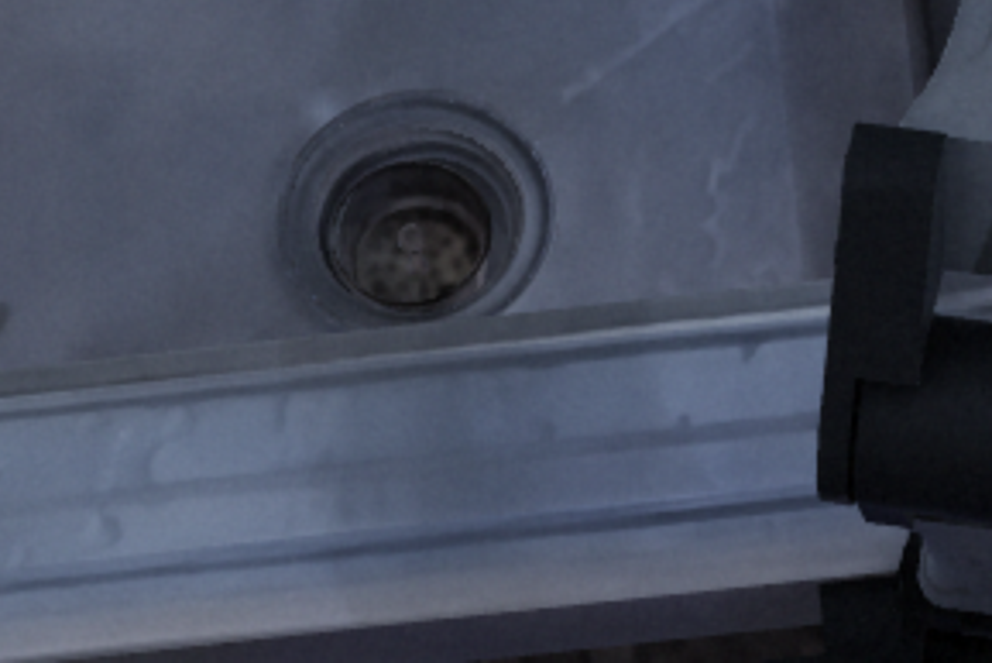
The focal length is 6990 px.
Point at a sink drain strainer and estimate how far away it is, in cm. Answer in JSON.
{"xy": [386, 231], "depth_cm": 291.8}
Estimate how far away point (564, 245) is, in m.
2.856
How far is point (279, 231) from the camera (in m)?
2.869
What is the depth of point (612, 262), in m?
2.850
